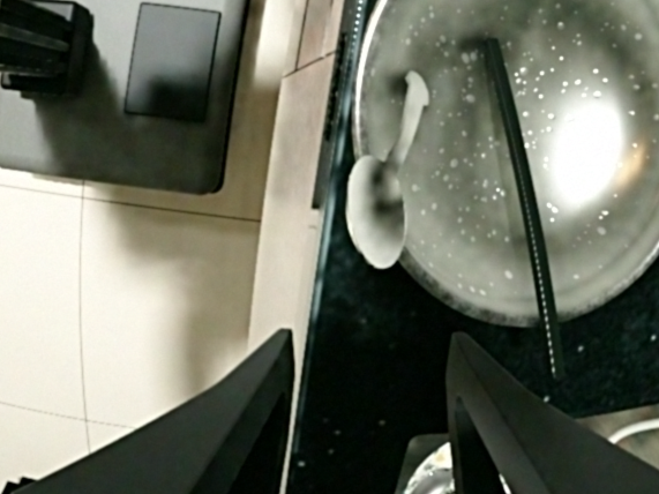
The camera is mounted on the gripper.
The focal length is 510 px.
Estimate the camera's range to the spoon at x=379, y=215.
17.2 cm.
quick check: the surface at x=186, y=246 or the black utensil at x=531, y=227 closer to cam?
The black utensil at x=531, y=227.
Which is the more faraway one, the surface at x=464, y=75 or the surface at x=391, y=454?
The surface at x=391, y=454.
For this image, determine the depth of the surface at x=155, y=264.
111.7 cm.
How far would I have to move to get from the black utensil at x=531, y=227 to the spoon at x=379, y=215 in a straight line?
7.9 cm.
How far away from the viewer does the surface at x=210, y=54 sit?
81.6 cm.
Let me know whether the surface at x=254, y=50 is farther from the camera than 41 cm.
Yes.
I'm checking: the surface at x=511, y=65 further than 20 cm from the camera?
Yes.
